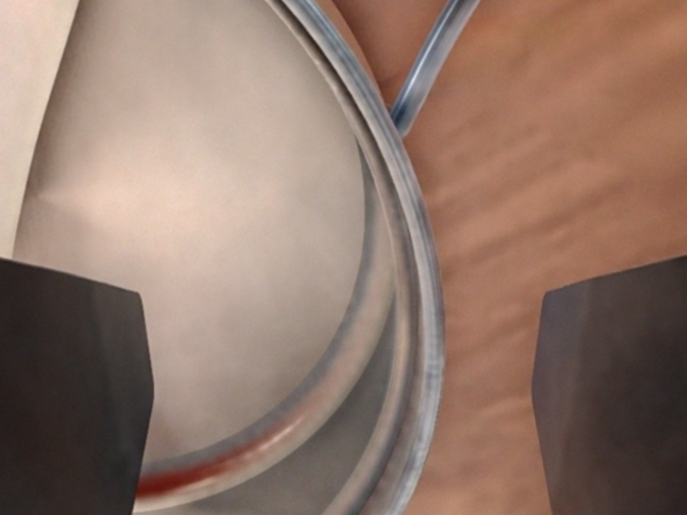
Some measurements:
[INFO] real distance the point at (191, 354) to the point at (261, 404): 11 millimeters
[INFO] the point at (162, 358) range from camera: 143 millimeters
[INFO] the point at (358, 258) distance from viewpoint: 133 millimeters
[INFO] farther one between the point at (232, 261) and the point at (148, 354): the point at (232, 261)
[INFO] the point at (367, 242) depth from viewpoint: 132 millimeters
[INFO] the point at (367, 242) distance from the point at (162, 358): 31 millimeters
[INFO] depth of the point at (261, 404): 144 millimeters
